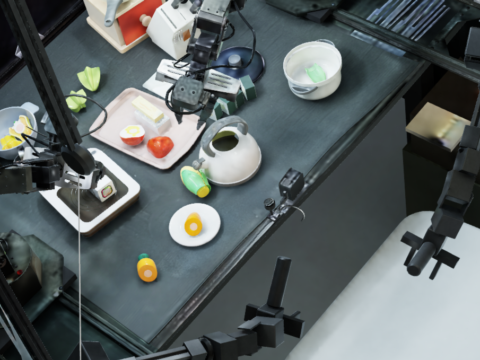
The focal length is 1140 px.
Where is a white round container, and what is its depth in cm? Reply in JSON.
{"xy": [298, 85], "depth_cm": 227.1}
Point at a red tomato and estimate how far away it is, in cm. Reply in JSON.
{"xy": [163, 143], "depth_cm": 229.6}
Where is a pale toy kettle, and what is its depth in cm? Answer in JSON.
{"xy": [235, 167], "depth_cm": 219.0}
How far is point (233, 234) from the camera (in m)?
2.156
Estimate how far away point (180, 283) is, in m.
2.116
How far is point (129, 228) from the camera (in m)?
2.219
